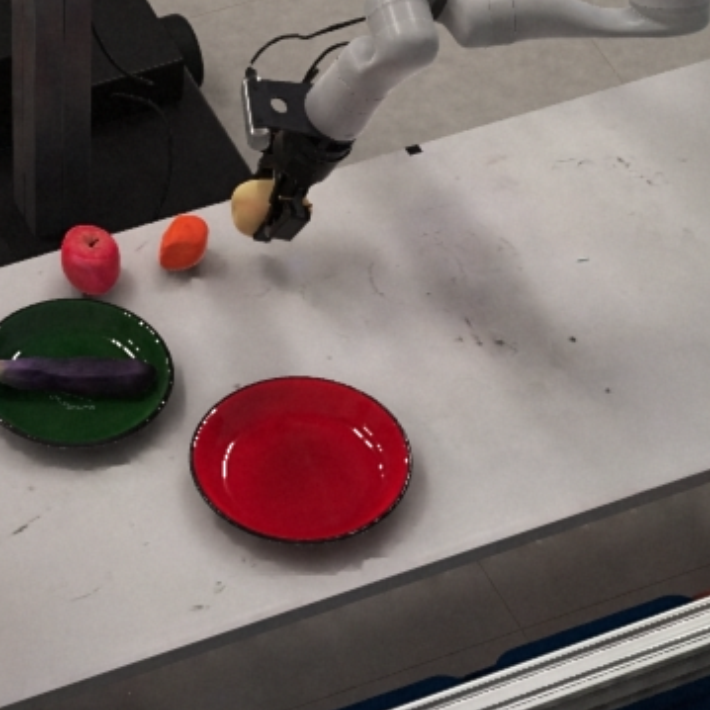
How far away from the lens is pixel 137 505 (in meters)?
4.21

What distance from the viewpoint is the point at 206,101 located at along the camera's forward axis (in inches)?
207.14

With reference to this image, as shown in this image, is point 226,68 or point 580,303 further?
point 226,68

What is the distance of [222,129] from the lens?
5221mm

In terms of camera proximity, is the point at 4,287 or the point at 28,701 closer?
the point at 28,701

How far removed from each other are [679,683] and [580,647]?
0.13 meters

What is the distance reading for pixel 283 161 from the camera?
169.22 inches

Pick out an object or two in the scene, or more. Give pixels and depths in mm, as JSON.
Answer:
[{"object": "red plate", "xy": [313, 447], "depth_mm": 4272}, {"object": "green plate", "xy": [91, 321], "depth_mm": 4370}, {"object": "yellow pear", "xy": [248, 216], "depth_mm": 4383}, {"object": "red apple", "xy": [93, 273], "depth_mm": 4377}, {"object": "purple eggplant", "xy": [56, 374], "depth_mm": 4291}]

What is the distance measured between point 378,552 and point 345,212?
52.4 cm

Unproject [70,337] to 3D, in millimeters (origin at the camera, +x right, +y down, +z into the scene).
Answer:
(-326, -20, 4366)

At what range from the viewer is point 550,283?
14.667 feet

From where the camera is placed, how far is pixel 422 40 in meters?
4.09

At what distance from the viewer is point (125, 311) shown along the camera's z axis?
14.301ft

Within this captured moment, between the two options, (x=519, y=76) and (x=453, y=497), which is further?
(x=519, y=76)

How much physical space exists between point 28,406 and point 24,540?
194 mm

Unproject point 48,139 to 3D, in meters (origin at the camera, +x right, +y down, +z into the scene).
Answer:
(-0.396, -0.278, 4.921)

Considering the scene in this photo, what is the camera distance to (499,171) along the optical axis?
459.4cm

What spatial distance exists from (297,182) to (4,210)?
2.855 ft
